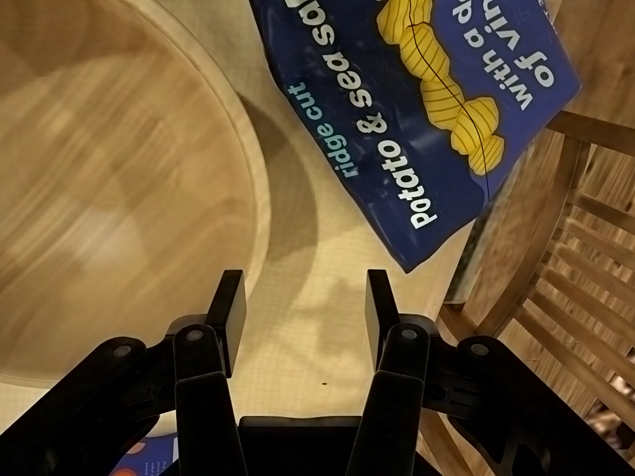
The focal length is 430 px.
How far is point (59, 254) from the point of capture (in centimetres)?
36.3

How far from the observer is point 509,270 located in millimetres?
1435

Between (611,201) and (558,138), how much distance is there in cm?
31.3

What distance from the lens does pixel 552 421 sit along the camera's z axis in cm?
9.6

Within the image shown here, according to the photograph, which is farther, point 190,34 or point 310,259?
point 310,259

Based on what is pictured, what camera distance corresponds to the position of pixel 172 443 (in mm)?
500

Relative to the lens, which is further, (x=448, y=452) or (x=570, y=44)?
(x=570, y=44)

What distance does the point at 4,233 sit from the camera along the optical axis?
0.34m

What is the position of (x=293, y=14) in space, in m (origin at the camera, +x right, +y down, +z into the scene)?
(-0.013, -0.117, 0.227)

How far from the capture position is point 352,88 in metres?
0.25

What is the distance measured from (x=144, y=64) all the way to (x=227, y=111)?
0.12 m

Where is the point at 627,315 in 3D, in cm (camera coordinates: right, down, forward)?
(114.3, 28.7, 159.0)

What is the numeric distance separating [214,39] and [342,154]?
15.1 cm

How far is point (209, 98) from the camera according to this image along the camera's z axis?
0.28 metres

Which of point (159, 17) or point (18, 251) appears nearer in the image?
point (159, 17)

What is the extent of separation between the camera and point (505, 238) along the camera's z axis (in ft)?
4.52

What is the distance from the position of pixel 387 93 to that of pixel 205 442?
21.8 cm
